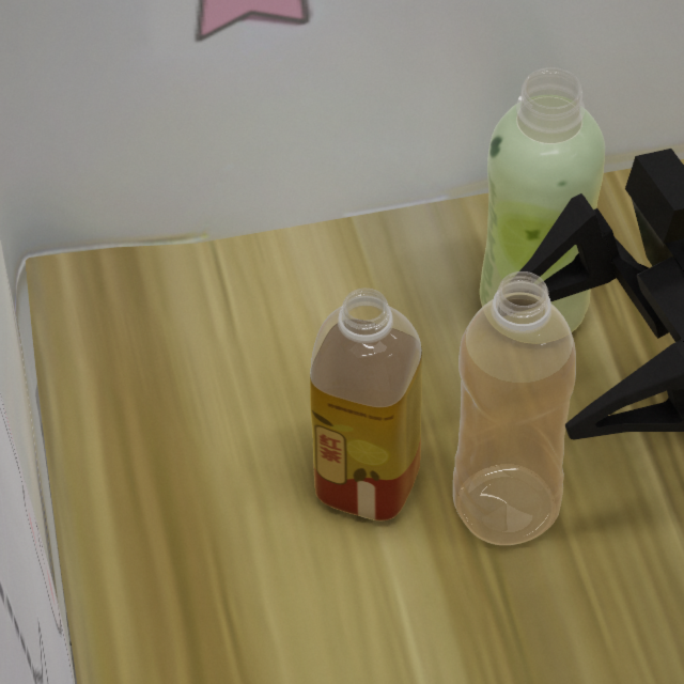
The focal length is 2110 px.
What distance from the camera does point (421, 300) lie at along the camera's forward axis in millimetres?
1375

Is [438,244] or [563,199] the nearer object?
[563,199]

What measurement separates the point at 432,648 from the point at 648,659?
0.406 ft

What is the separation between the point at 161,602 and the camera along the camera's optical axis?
4.056 feet

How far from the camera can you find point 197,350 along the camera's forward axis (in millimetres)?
1353

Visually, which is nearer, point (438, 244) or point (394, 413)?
point (394, 413)

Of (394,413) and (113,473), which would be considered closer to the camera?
(394,413)

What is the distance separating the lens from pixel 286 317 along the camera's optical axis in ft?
4.488

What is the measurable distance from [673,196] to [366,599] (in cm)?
31.4

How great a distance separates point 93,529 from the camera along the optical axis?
4.163 feet

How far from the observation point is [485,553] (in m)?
1.253

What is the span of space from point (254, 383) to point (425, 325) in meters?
0.119

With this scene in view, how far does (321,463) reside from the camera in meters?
1.236

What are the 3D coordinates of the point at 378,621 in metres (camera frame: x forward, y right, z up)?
(1.226, 0.021, -0.163)

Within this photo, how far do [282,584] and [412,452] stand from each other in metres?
0.109

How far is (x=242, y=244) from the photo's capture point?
1408 mm

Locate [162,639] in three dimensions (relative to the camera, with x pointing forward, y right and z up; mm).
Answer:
(1221, -104, -173)
